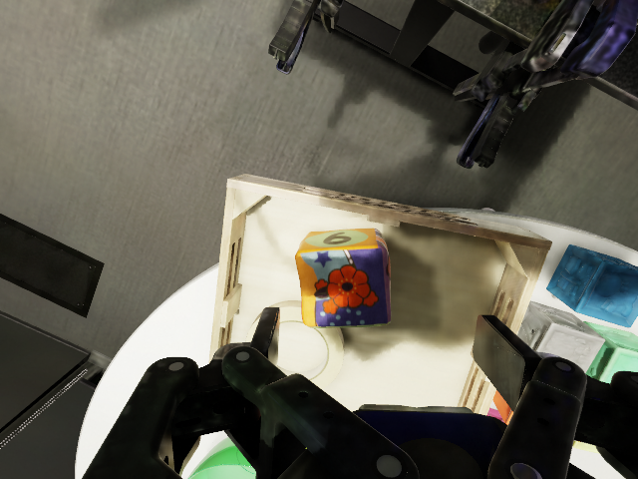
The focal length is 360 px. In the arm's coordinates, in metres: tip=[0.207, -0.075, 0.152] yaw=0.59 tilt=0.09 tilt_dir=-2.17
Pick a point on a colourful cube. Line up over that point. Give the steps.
Colourful cube: at (337, 280)
Going straight down, the gripper lands at: (360, 220)
Gap right in the picture ≈ -0.020 m
Gap up in the picture ≈ -0.039 m
Picture right, in the arm's axes = (cos(yaw), sin(yaw)) = (cos(0.59), sin(0.59)) = (0.831, 0.556)
Picture up, in the arm's axes = (-sin(yaw), cos(yaw)) = (-0.556, 0.831)
Move = gap right * picture right + gap up * picture up = -0.020 * (0.831, 0.556) + (-0.039) * (-0.556, 0.831) = (0.005, -0.044) m
Target = tip + move = (0.207, -0.075) + (0.005, -0.044) = (0.212, -0.119) m
Length of the move = sqrt(0.005^2 + (-0.044)^2) = 0.044 m
Lined up before moving (within 0.02 m)? 0.044 >= 0.02, so no
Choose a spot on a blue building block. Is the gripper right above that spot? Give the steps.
Blue building block: at (610, 295)
Going straight down, the gripper lands at: (360, 220)
Gap right in the picture ≈ 0.231 m
Gap up in the picture ≈ -0.047 m
Picture right, in the arm's axes = (cos(yaw), sin(yaw)) = (cos(0.59), sin(0.59)) = (0.831, 0.556)
Picture up, in the arm's axes = (-sin(yaw), cos(yaw)) = (-0.556, 0.831)
Move = gap right * picture right + gap up * picture up = 0.231 * (0.831, 0.556) + (-0.047) * (-0.556, 0.831) = (0.218, 0.089) m
Target = tip + move = (0.207, -0.075) + (0.218, 0.089) = (0.425, 0.014) m
Length of the move = sqrt(0.218^2 + 0.089^2) = 0.235 m
Lined up (within 0.02 m)? 0.235 >= 0.02, so no
